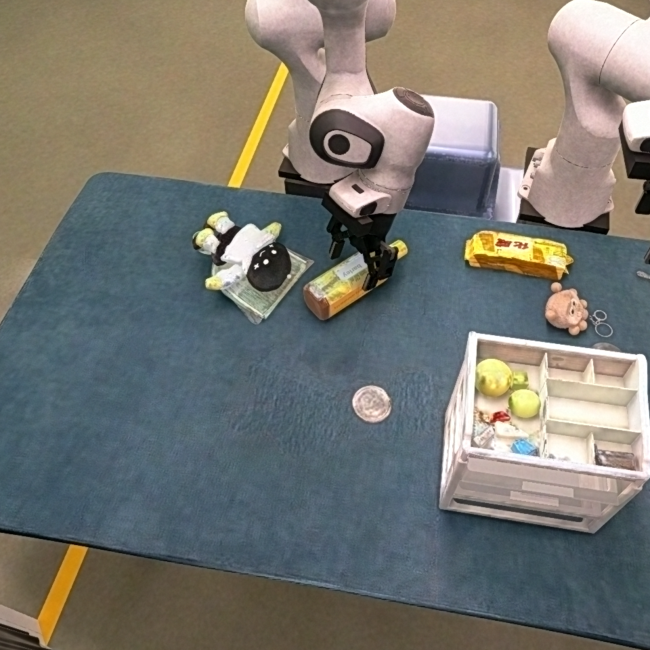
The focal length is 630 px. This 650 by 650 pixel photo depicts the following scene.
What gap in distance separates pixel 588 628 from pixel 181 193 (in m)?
1.03

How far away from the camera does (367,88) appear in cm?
96.5

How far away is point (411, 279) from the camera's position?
45.77 inches

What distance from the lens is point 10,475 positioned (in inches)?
38.53

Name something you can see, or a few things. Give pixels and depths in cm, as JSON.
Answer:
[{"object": "larger yellow-green ball", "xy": [498, 379], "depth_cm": 78.6}, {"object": "teddy bear keychain", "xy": [567, 313], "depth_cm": 106.3}, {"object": "yellow snack package", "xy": [523, 258], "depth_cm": 113.0}]

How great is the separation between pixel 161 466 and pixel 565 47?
914 millimetres

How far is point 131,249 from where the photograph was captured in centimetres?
121.8

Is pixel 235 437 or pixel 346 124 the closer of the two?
pixel 346 124

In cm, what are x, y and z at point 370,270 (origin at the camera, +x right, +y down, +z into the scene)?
(7.7, -9.2, 106.3)

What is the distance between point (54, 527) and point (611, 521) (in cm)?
79.6

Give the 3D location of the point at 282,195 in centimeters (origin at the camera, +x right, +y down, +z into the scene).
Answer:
(-8.7, -26.6, 128.9)

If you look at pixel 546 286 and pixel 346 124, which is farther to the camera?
pixel 546 286

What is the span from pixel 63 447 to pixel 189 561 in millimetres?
273

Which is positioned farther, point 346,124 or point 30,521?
point 30,521

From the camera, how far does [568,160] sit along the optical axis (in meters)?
1.11

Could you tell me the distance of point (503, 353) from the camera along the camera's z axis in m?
0.83

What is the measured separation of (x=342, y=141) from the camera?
0.90 metres

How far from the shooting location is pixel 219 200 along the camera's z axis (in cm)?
128.6
